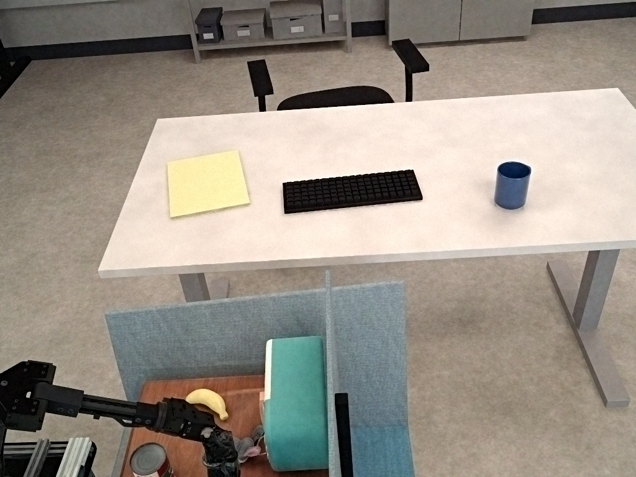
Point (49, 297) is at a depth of 2.54 m.
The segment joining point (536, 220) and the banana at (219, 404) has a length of 0.87 m.
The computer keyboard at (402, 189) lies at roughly 1.68 m from the camera.
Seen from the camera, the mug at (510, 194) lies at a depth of 1.56 m.
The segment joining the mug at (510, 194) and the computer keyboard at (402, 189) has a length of 0.27 m.
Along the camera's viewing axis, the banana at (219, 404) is 1.24 m out.
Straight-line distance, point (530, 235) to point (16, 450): 1.20 m.
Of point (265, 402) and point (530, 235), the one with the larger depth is point (530, 235).
